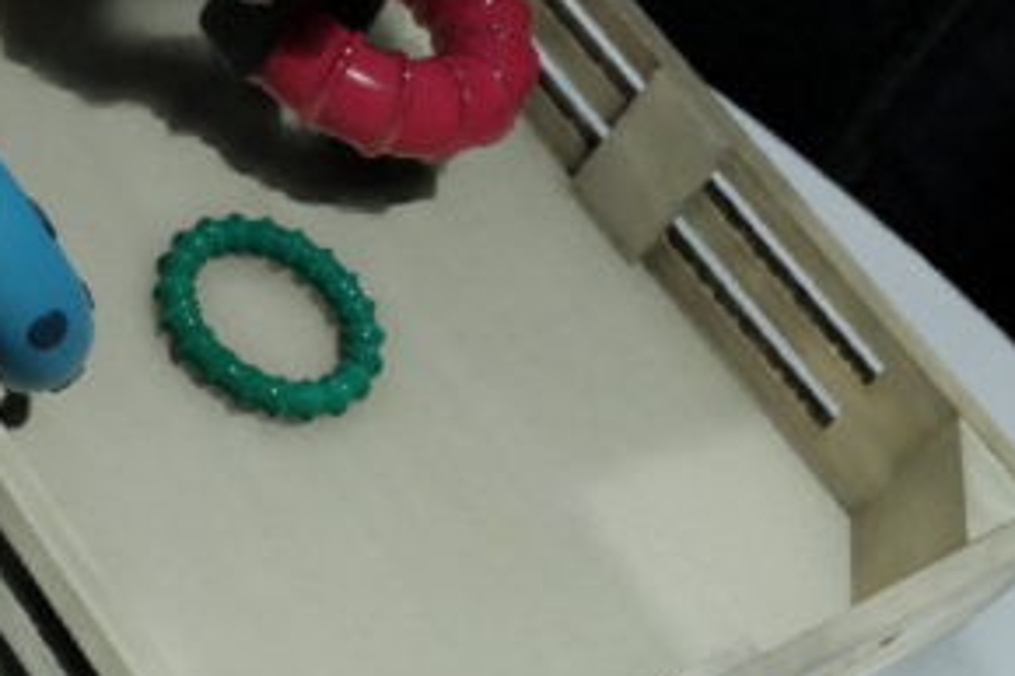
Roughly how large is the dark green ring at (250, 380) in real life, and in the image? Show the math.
Physical span ≈ 6.2 cm
Edges: (168, 250), (370, 385)
Apparent span = √((370 - 168)² + (385 - 250)²) = 243 px
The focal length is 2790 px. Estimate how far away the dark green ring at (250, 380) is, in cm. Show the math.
Depth = focal length × physical span / apparent span = 2790 × 6.2 / 243 = 71.2 cm
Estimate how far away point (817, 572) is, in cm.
74.2
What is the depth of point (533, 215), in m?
0.791
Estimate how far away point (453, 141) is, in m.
0.724
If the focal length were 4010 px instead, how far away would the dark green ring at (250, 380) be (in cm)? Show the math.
Depth = focal length × physical span / apparent span = 4010 × 6.2 / 243 = 102.3 cm
